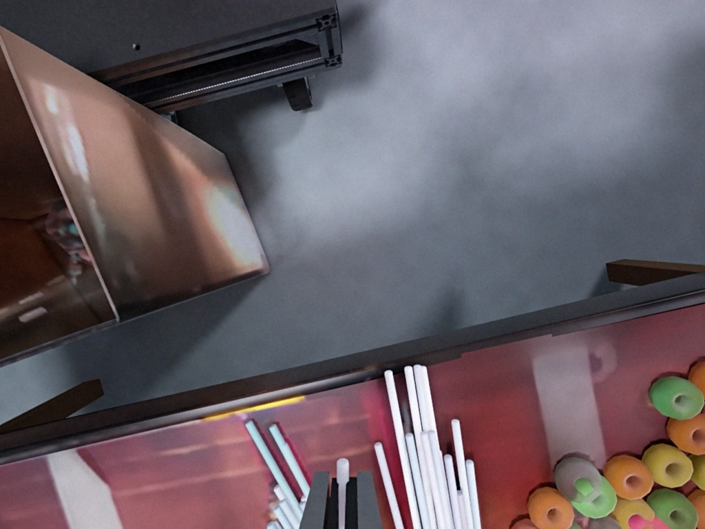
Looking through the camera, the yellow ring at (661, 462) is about 0.13 meters away.
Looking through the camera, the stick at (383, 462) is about 0.14 meters away.
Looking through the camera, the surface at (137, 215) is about 0.39 meters away.
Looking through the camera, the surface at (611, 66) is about 0.73 meters away.
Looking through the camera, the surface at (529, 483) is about 0.14 meters away.
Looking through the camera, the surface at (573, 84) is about 0.74 meters away.
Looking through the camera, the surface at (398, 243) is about 0.78 meters away.
